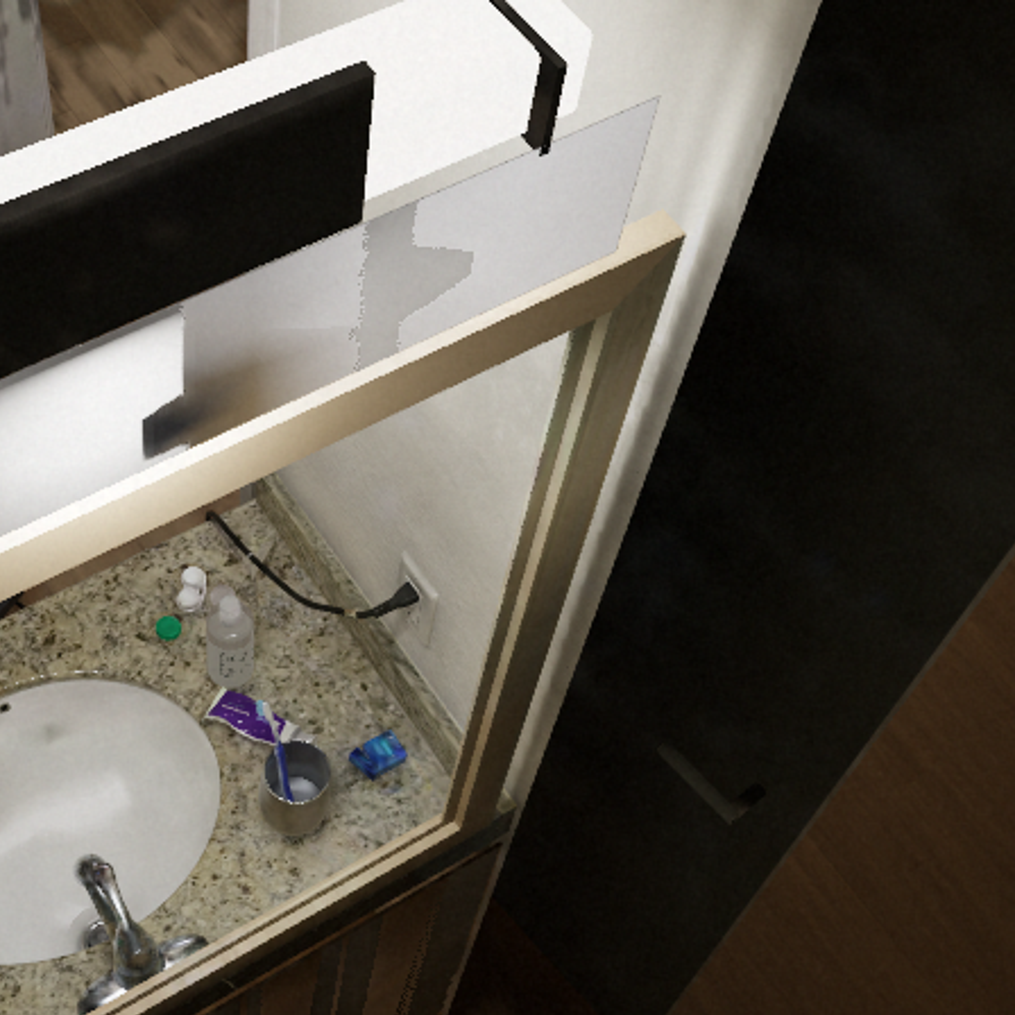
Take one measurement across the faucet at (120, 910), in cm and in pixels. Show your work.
Physical span ≈ 12.6 cm
Endpoints: (105, 863), (142, 975)
Span in the image = √((142 - 105)² + (975 - 863)²) = 118 px
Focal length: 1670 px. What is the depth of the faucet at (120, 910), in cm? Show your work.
Depth = focal length × physical span / span in the image = 1670 × 12.6 / 118 = 178.3 cm
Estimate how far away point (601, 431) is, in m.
1.245
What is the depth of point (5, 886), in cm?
206.9
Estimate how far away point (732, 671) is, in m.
1.822
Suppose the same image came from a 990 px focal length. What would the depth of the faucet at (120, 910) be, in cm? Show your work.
Depth = focal length × physical span / span in the image = 990 × 12.6 / 118 = 105.7 cm
